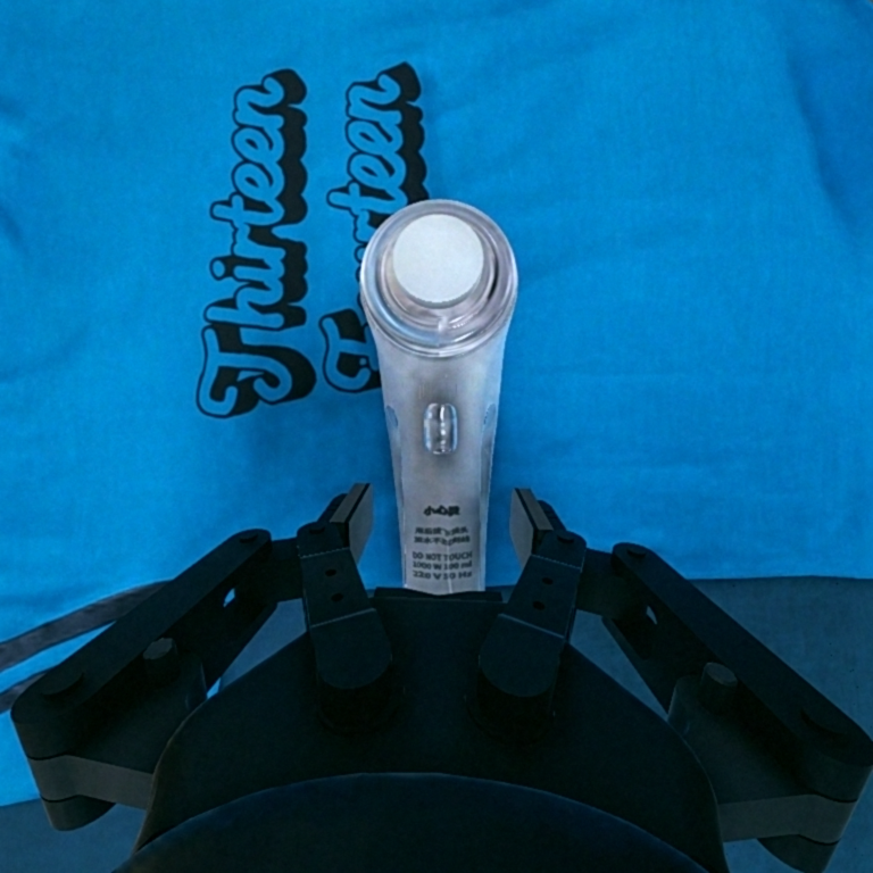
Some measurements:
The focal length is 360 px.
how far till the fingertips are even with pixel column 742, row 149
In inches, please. Approximately 4.4 inches
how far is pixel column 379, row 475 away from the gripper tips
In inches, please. Approximately 2.9 inches
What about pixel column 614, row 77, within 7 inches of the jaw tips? No
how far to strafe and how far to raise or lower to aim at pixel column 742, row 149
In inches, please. Right 6.8 inches, up 6.9 inches
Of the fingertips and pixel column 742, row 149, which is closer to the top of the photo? Pixel column 742, row 149
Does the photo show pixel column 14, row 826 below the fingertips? Yes
